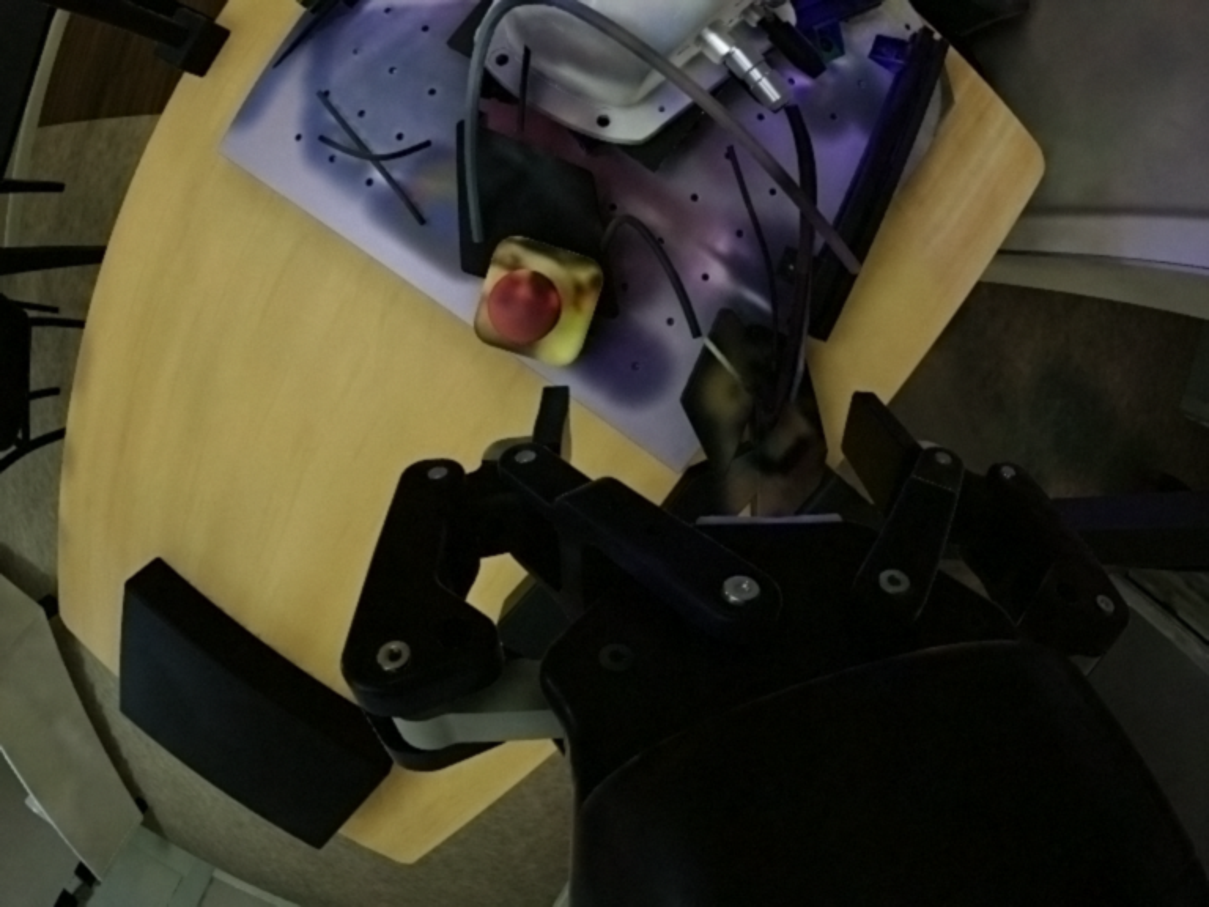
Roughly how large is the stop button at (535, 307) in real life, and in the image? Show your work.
True size ≈ 7.0 cm
Endpoints: (521, 355), (555, 247)
Size in pixels = √((555 − 521)² + (355 − 247)²) = 113 px
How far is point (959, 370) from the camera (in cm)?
129.5
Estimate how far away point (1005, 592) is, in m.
0.101
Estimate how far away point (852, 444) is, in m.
0.154
